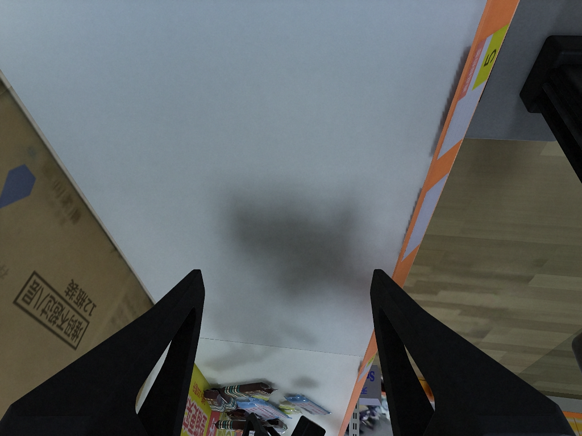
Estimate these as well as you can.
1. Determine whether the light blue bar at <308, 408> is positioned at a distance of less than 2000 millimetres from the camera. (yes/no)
yes
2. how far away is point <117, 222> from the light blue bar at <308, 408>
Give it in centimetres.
~63.9 centimetres
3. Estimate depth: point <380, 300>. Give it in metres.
~0.132 metres
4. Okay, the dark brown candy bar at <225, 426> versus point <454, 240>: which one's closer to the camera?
the dark brown candy bar at <225, 426>
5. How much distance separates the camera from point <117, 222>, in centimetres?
~36.0 centimetres
